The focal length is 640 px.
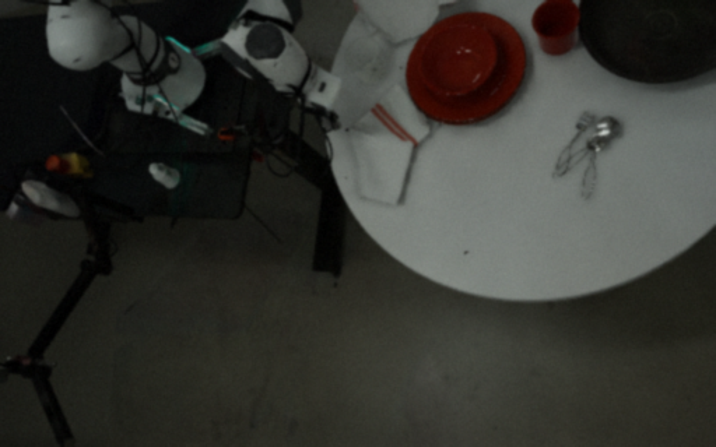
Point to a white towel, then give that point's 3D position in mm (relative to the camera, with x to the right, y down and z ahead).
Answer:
[397, 119], at (88, -230, 1421)

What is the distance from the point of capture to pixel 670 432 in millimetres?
1742

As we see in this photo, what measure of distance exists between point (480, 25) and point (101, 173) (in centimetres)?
100.7

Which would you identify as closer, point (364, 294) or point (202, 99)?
point (202, 99)

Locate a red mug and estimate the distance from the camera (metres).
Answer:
(557,23), 1.364 metres

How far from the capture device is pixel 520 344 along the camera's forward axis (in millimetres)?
1934

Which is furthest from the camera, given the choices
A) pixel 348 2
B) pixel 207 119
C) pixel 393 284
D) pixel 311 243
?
pixel 348 2

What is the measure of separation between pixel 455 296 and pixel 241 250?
0.81 metres

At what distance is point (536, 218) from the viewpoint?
127.7 centimetres

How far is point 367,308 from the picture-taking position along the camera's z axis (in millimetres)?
2131

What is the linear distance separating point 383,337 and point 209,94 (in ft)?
3.17

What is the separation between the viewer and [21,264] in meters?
2.71

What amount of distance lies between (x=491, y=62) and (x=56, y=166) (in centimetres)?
107.0

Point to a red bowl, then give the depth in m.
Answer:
[441, 56], 1.406 m

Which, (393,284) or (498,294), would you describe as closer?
(498,294)

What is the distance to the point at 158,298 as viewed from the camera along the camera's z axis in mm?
2427

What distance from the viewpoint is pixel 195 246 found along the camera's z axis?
7.972 feet

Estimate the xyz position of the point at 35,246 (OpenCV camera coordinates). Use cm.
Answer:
(-135.8, 9.7, 270.8)

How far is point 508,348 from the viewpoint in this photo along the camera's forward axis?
1.94m

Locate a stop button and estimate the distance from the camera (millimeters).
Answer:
(62, 166), 1600 millimeters

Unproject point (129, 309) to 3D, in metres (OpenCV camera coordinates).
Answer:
(-0.875, 0.329, 2.460)
